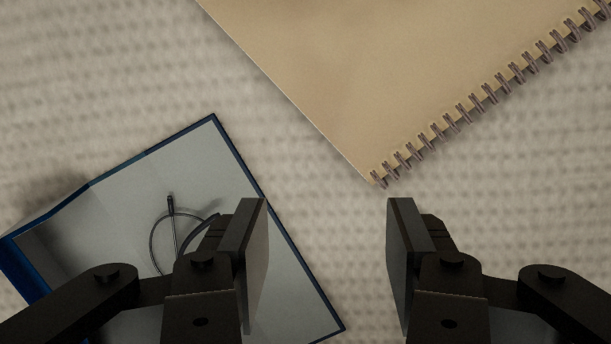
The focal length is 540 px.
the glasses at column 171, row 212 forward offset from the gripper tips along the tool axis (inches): 5.8
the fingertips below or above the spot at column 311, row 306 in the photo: above
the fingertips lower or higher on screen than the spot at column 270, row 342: higher
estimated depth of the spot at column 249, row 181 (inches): 12.3
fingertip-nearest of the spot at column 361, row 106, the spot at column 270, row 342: spot at column 361, row 106
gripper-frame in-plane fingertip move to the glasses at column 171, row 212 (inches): 3.5 left, then 2.2 down
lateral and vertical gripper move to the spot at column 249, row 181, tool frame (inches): 1.8 left, then 1.5 down
